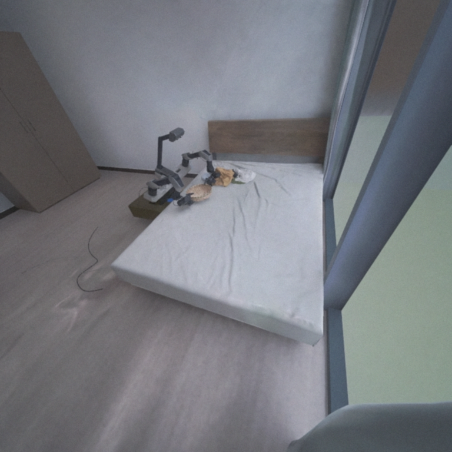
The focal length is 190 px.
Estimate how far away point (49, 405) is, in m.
1.15
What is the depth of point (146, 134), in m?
3.06
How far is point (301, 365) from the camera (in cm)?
117.4
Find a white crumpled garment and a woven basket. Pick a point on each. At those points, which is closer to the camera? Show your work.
White crumpled garment: at (245, 178), depth ~ 213.8 cm
Woven basket: at (204, 196), depth ~ 188.7 cm
Depths: 188.7 < 213.8
Closer: woven basket
